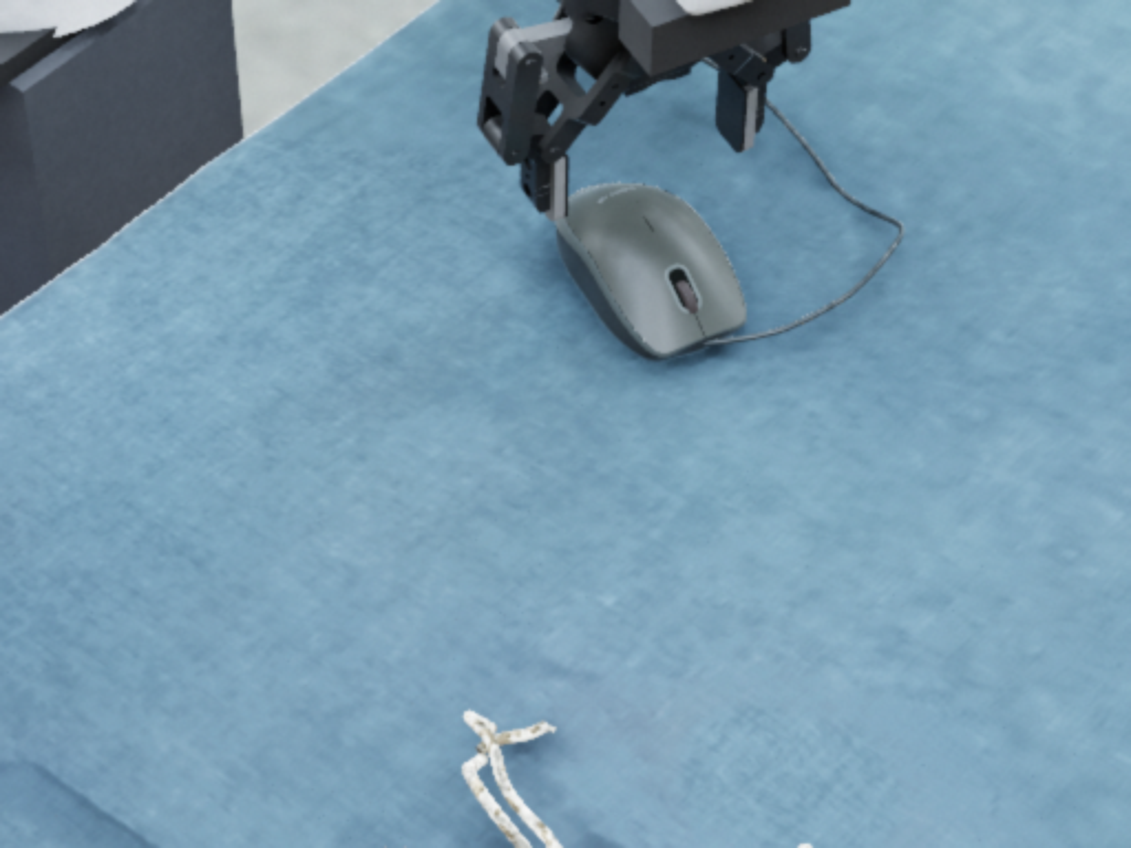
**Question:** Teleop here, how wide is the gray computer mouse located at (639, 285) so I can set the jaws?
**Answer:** 0.2 ft.

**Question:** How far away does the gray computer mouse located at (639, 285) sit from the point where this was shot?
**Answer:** 4.5 ft.

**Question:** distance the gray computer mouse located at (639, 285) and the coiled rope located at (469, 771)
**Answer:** 0.9 ft.

